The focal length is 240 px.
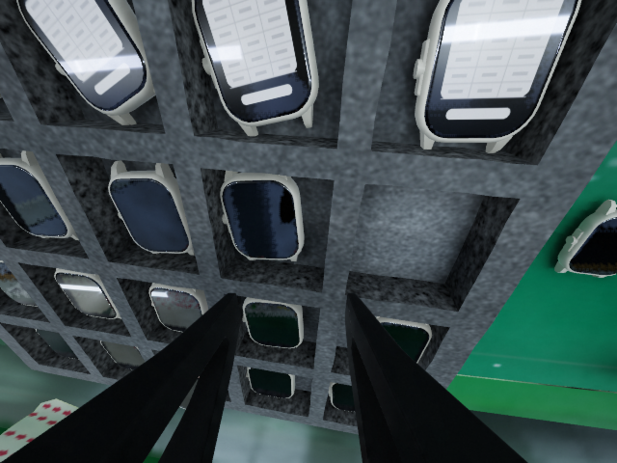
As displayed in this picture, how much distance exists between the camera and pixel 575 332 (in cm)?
21.0

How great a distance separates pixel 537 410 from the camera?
27.5 centimetres

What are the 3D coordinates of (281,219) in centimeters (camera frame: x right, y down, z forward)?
(-1.3, -0.6, 11.6)

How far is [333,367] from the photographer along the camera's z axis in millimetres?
166

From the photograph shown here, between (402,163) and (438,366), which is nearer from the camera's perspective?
(402,163)

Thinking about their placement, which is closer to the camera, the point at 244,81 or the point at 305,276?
the point at 244,81

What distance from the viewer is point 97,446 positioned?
36 millimetres

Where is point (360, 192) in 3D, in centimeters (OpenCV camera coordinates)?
(2.0, -1.5, 9.5)

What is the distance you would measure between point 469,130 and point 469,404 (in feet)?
1.134

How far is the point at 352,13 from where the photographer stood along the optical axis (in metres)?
0.069

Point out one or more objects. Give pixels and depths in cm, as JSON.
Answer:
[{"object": "watch", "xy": [254, 61], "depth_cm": 8.4}, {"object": "beige smartwatch", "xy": [258, 235], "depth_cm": 12.3}]

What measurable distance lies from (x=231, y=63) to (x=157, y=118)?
0.168 ft

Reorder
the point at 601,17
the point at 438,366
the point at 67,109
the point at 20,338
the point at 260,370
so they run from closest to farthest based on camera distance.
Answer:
the point at 601,17, the point at 67,109, the point at 438,366, the point at 260,370, the point at 20,338

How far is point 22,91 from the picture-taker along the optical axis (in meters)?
0.094

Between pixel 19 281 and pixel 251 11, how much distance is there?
0.726ft

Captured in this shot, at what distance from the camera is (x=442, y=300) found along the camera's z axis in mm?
125

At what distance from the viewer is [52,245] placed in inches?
5.86

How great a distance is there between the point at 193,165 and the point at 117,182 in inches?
1.98
